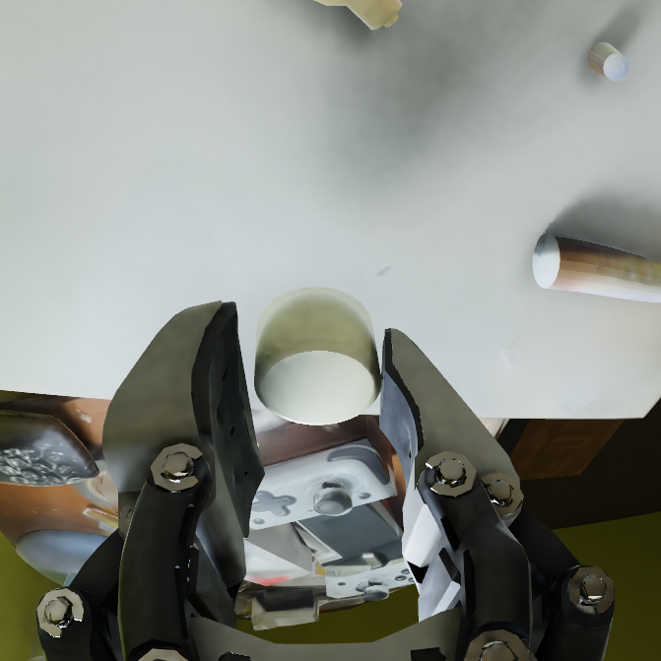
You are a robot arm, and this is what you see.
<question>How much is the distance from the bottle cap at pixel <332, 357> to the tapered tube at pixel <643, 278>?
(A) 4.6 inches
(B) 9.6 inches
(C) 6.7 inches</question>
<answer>(A)</answer>
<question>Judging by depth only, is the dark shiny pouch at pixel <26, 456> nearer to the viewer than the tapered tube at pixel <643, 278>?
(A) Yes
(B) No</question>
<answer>(B)</answer>
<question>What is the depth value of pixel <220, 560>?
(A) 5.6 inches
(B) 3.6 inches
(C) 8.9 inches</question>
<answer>(B)</answer>
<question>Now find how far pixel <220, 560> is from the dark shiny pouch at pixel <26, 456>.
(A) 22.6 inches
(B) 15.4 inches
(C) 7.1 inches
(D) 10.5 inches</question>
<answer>(C)</answer>
